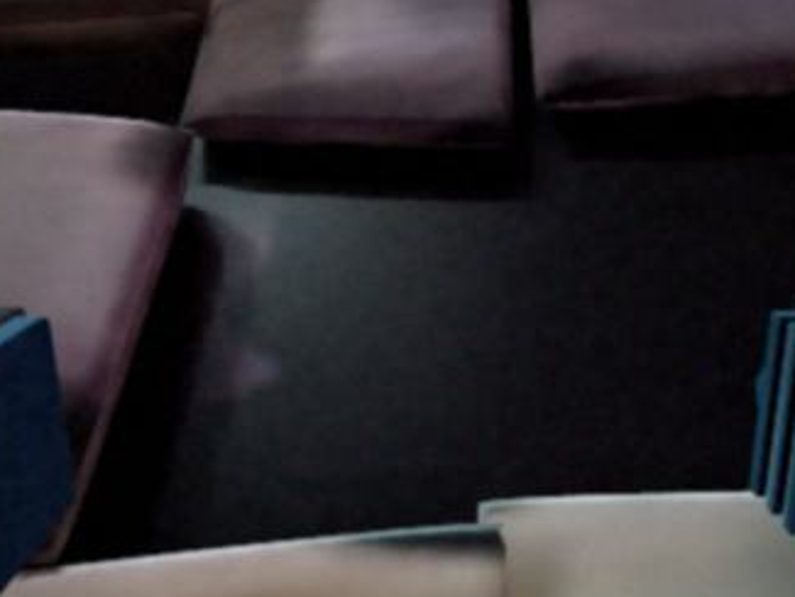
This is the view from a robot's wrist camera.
### Which direction along the image's vertical axis must the gripper shift to point at the spot at (86, 192)?
up

### How far does the spot at (86, 192) lie from the point of view of this shot?
14.2 centimeters

